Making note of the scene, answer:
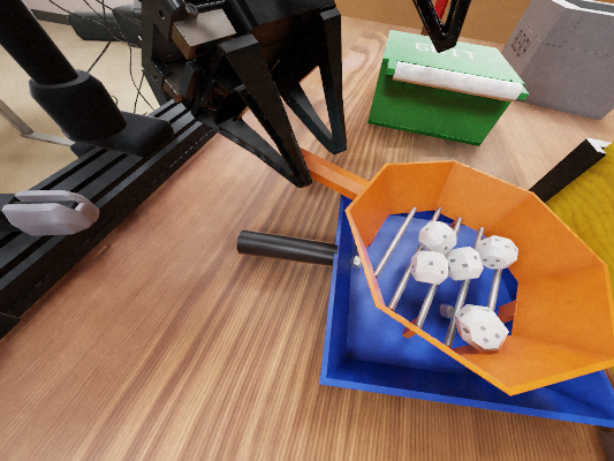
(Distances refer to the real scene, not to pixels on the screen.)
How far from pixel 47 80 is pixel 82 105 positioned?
0.020 meters

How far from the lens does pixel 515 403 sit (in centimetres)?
9.6

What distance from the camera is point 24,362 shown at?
135 millimetres

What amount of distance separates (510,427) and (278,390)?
0.426ft

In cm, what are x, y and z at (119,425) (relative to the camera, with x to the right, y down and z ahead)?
(-9.1, 9.6, 11.8)

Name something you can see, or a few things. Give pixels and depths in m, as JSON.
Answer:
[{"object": "bin", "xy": [406, 97], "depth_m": 0.252}, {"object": "stone", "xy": [494, 257], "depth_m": 0.131}, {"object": "sieve", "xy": [544, 330], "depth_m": 0.107}]

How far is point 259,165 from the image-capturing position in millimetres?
237

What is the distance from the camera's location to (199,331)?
5.62 inches

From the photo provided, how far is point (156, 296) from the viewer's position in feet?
0.511

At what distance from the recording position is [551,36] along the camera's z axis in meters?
0.286

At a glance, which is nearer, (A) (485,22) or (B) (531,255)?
(B) (531,255)

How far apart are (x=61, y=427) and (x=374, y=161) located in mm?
293

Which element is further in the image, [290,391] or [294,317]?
[294,317]

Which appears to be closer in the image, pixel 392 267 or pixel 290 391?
pixel 290 391

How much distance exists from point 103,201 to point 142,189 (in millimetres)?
30

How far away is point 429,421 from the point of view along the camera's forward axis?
0.371 ft

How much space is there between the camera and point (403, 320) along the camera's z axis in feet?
0.298

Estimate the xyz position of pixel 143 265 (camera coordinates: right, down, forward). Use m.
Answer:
(-0.114, 0.025, 0.169)
